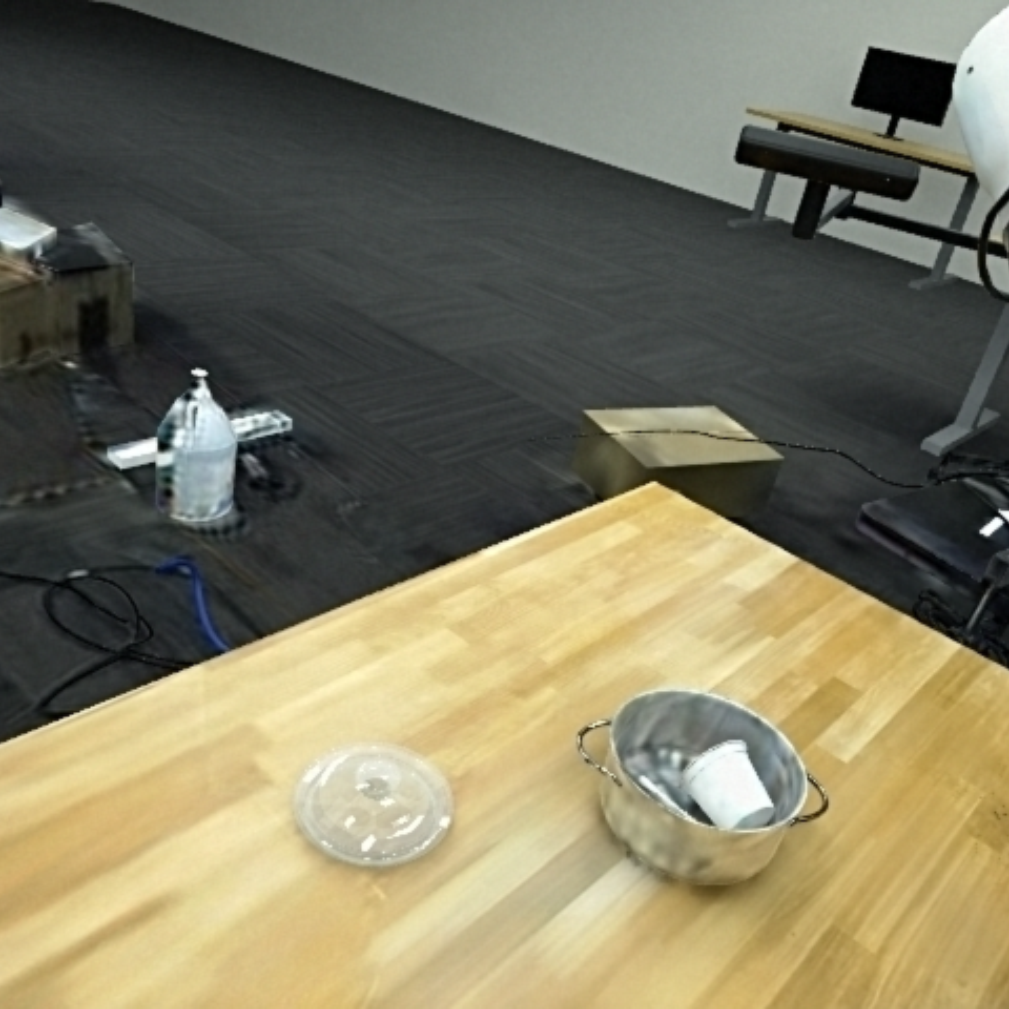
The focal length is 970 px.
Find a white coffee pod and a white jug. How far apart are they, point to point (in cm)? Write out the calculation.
White coffee pod: at (738, 797), depth: about 58.5 cm
White jug: at (204, 478), depth: about 211.8 cm
Offset across the image: about 84.0 cm
Depth offset = 211.8 - 58.5 = 153.3 cm
Distance = sqrt(offset across the image^2 + depth offset^2) = sqrt(84.0^2 + 153.3^2) = 174.8 cm
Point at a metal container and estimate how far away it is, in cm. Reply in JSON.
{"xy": [669, 719], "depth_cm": 64.6}
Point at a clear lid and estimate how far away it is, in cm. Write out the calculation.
Position in the image: (392, 799)
Edges: (292, 804), (453, 804)
Size in the image = 453 - 292 = 161 px
Real size: about 9.2 cm
Distance from the camera = focal length * real size / size in the image = 970 * 9.2 / 161 = 55.4 cm
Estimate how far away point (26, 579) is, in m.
1.89
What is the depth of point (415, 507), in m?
2.41
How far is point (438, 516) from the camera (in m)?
2.39
